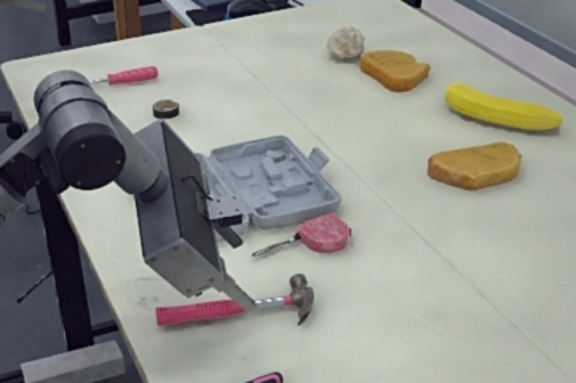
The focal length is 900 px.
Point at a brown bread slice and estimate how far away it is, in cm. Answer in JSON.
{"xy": [466, 162], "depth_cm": 120.6}
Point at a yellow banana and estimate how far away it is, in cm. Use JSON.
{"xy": [496, 115], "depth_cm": 130.7}
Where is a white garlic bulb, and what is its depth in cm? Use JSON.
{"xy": [346, 47], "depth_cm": 152.1}
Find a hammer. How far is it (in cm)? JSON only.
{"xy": [185, 310], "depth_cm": 100.3}
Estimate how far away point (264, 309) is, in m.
1.023
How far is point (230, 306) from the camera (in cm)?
100.5
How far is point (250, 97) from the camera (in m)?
1.455
